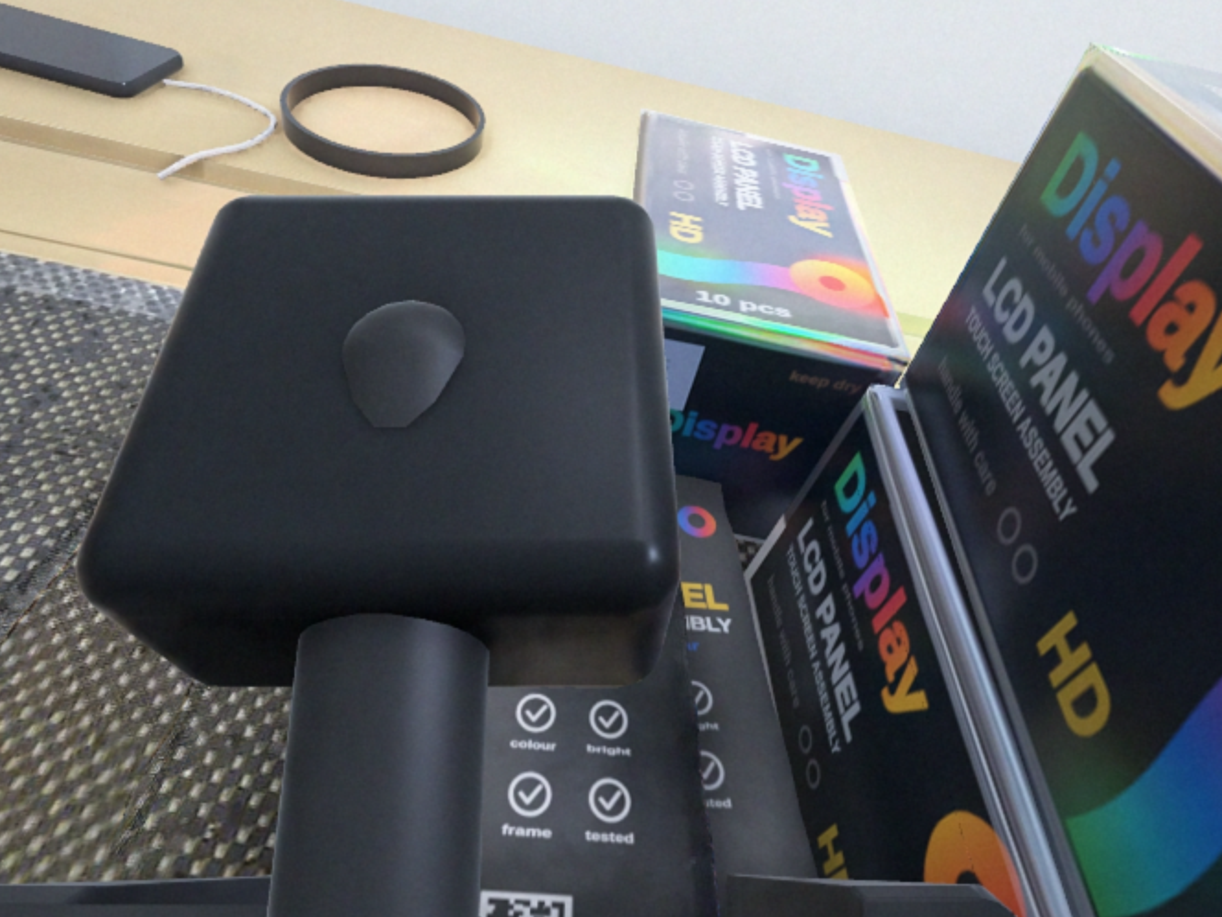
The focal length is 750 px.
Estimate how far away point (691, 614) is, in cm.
24.7
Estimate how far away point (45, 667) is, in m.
0.228
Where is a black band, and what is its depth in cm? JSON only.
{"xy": [359, 166], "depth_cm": 47.5}
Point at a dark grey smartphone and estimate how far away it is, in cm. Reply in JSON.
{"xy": [23, 43], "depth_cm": 49.1}
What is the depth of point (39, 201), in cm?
40.1
